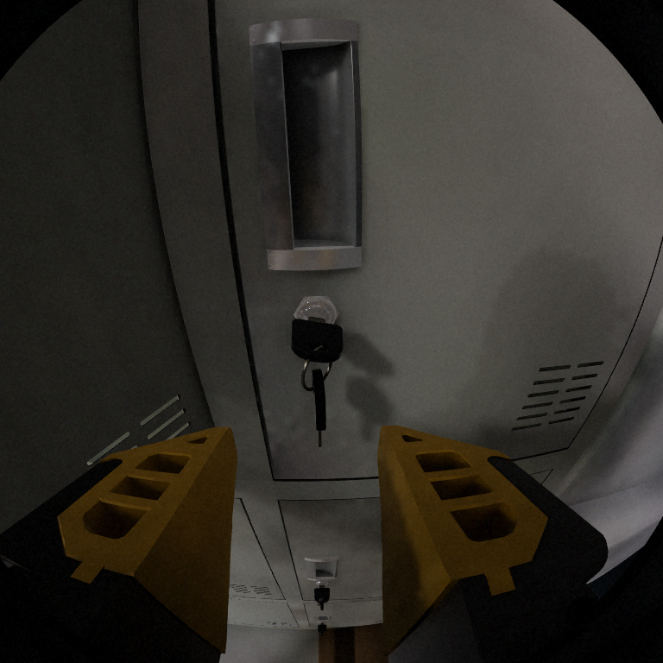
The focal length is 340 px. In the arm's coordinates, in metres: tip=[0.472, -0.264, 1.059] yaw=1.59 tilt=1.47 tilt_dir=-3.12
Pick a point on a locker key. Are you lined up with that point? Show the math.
Locker key: at (328, 346)
Spot straight below the gripper: (320, 650)
Gap right in the picture ≈ 0.008 m
Gap up in the picture ≈ 0.049 m
Picture right, in the arm's axes = (cos(yaw), sin(yaw)) = (cos(1.59), sin(1.59)) = (-0.019, 1.000)
Picture up, in the arm's axes = (-sin(yaw), cos(yaw)) = (-1.000, -0.019)
Move = gap right × picture right + gap up × picture up = 0.008 × (-0.019, 1.000) + 0.049 × (-1.000, -0.019) = (-0.049, 0.007) m
New position = tip + move = (0.472, -0.264) + (-0.049, 0.007) = (0.423, -0.257) m
Length of the move = √((-0.049)² + 0.007²) = 0.049 m
Lined up (within 0.02 m)? 0.049 ≥ 0.02, so no
